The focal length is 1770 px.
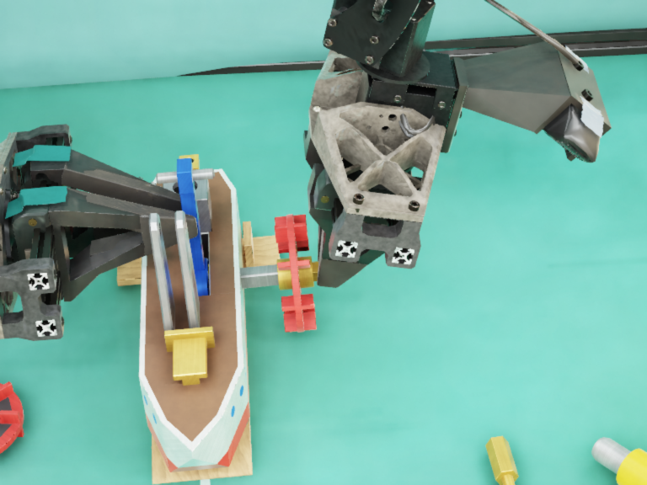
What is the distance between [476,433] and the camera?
3.160ft

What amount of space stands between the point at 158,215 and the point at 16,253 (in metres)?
0.086

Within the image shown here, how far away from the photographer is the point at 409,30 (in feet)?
2.948

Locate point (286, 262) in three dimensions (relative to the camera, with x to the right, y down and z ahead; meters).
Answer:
(-0.020, 0.011, 0.983)

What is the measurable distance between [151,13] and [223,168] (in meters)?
0.135

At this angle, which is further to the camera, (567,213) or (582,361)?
(567,213)

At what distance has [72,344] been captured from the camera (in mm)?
1042

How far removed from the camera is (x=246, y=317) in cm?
105.1

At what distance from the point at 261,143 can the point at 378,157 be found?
0.927 feet

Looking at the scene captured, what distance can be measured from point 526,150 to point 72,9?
1.082ft

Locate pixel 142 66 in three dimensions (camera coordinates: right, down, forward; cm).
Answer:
(-12.8, -12.4, 125.0)

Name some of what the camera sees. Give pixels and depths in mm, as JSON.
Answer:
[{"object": "pin", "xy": [505, 467], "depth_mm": 926}, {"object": "paddle wheel assembly", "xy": [294, 305], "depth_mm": 987}]

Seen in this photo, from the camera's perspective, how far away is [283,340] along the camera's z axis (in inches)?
40.65

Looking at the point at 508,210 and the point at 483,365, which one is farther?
the point at 508,210

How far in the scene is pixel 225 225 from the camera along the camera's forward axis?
1.036 metres

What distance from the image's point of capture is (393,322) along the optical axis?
1038mm

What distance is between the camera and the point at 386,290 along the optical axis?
106.1 cm
